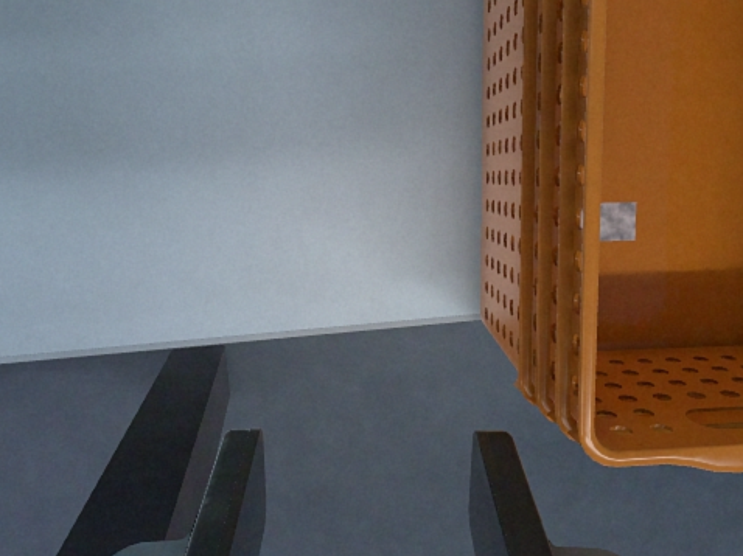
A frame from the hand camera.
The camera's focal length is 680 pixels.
Compared with the fingertips, the orange basket at <498, 126> sits off to the side by 7.2 centimetres to the right.
Projected onto the approach axis, the distance from the fingertips to the orange basket at <498, 126> comes to 26.0 centimetres.
Along the gripper's pointing direction, the spot at <725, 213> lies ahead of the fingertips by 24.1 centimetres.
In this image, the spot at <549, 345> sits on the gripper's right.
The approach-axis offset between the TCP and the spot at <549, 345> is 15.0 centimetres.
